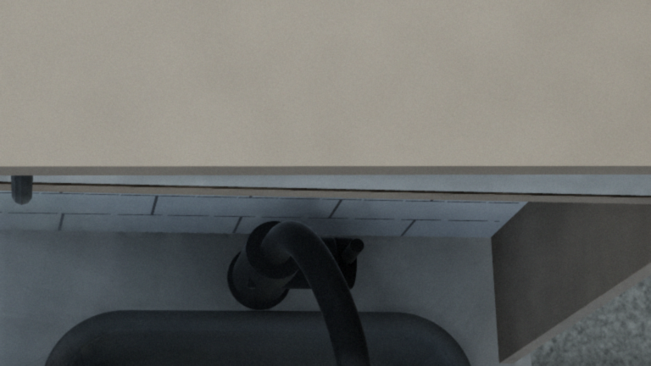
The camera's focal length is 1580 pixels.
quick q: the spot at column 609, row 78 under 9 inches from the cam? no
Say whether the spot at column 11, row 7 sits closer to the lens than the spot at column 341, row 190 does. yes
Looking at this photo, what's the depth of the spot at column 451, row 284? about 36.5 inches
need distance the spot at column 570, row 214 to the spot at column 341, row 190 about 8.5 inches
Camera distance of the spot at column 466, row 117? about 19.2 inches
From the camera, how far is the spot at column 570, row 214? about 31.6 inches
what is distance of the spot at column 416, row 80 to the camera about 19.2 inches
